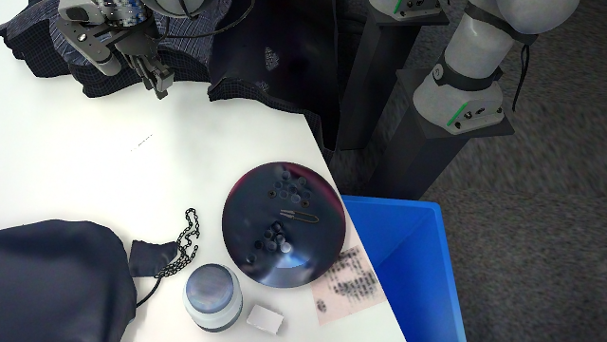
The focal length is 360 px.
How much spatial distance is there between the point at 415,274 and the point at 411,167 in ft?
1.03

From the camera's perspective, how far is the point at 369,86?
4.400ft

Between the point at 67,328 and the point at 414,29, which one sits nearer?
the point at 67,328

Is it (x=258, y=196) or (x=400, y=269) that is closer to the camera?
(x=258, y=196)

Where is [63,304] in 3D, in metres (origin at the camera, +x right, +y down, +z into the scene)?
(-0.357, 0.198, 0.531)

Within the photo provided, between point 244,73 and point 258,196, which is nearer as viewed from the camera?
point 258,196

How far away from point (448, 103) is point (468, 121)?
0.306ft

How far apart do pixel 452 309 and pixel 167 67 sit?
0.81 metres

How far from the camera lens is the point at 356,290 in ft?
2.10

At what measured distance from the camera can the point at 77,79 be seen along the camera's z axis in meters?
0.75

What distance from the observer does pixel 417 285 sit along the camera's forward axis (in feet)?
3.40

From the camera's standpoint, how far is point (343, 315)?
0.62 m

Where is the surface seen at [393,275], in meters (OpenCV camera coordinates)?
(0.306, 0.355, 1.224)

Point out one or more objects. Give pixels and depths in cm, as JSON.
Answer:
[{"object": "printed paper slip", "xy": [356, 292], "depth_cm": 64.0}, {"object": "small white box", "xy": [264, 323], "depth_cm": 57.7}, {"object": "cylindrical container", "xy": [211, 295], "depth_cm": 49.6}, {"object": "red rimmed dark dish", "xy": [239, 212], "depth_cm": 69.0}]

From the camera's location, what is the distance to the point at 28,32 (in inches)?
28.09

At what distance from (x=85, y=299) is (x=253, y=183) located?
0.34 metres

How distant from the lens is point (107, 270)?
0.56 meters

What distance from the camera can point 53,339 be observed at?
50.2 cm
